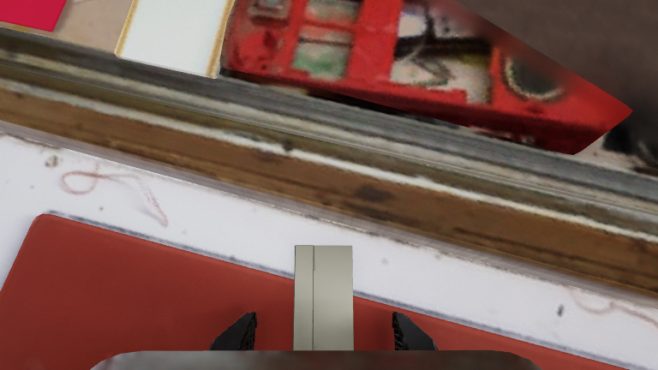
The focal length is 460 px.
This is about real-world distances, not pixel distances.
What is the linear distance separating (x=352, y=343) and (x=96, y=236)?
0.307 ft

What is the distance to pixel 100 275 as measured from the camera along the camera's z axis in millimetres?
152

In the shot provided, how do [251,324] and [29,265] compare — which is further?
[29,265]

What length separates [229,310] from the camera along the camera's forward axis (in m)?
0.15

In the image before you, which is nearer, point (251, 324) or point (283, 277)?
point (251, 324)

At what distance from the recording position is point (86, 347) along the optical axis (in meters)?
0.15

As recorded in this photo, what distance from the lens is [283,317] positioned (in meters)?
0.15

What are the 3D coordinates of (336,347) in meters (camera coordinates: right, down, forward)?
(0.002, 0.052, 0.146)

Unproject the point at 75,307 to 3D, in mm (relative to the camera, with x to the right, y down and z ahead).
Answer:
(-83, 40, 149)

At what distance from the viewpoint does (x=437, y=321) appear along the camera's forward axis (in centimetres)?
14.9

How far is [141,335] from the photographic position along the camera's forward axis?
14.7 cm

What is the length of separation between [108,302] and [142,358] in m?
0.13

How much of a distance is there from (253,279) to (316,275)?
0.02 m

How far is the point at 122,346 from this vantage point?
14.6 cm

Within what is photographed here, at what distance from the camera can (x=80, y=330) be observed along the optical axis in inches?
5.81

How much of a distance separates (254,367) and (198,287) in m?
0.12

